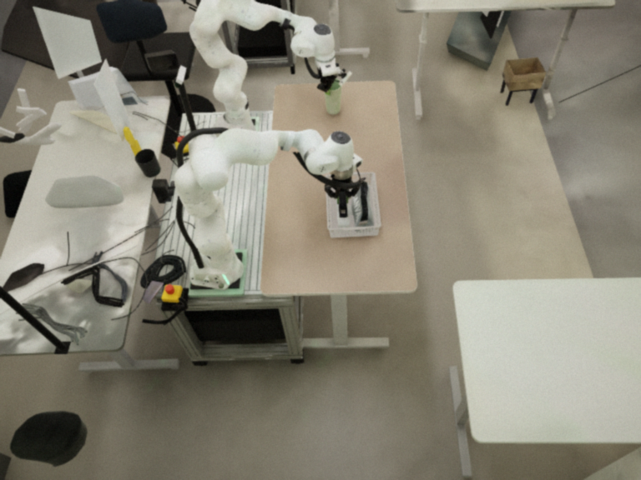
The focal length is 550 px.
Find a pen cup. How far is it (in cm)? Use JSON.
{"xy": [144, 161], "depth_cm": 252.6}
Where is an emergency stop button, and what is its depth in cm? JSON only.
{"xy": [175, 294], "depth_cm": 219.5}
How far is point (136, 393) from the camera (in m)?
2.816
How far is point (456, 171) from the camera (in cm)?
354.7
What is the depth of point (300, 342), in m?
2.641
